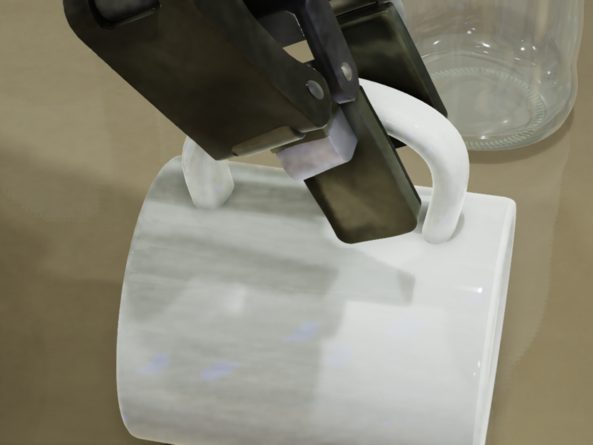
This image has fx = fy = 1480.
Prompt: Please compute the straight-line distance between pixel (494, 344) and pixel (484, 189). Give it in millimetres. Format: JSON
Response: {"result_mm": 99}

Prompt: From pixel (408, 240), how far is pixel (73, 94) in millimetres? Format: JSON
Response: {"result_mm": 234}

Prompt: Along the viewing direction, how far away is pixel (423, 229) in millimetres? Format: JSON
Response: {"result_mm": 381}

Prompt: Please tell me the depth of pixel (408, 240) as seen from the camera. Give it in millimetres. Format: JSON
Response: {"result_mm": 380}

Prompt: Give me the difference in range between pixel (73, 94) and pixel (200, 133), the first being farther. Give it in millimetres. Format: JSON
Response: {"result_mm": 265}

